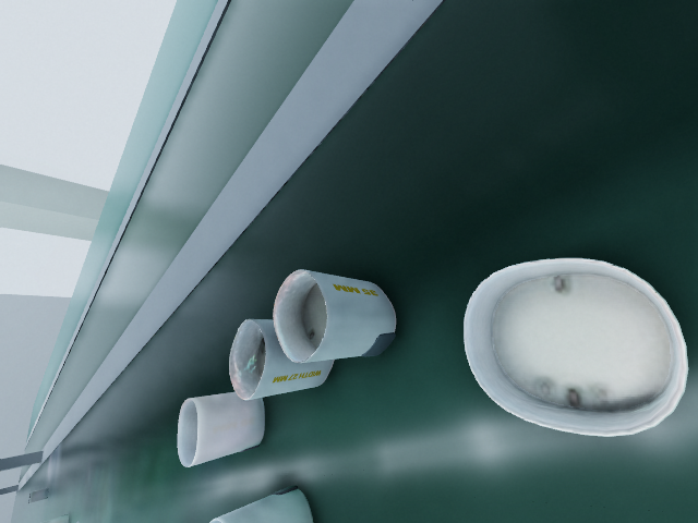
Operator: Measured from the camera, is the white container at column 620, row 375 farther than the spot at column 301, row 154? (Y/N)
Robot: N.
Operator: Measured from the camera, is the spot at column 592, row 512 farther than the spot at column 512, row 105? (Y/N)
Robot: N.
Operator: Measured from the camera, is the spot at column 315, row 434 farther than the spot at column 228, row 129? (Y/N)
Robot: N.
Operator: Guess how far the spot at column 385, row 252 is from the lens. Measure in inches.
Robot: Maybe 4.9 inches.
Operator: How far is the spot at column 512, row 105 to the white container at column 620, row 375 (inches)?
Robot: I get 3.2 inches.
